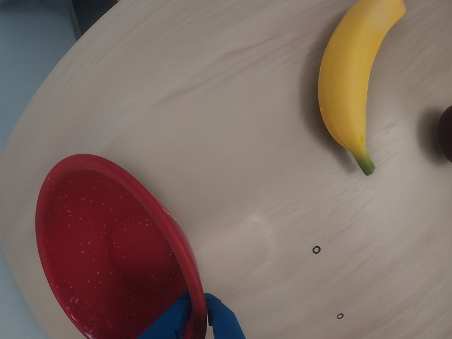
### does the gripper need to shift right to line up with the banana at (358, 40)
Yes

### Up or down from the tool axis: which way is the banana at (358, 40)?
Up

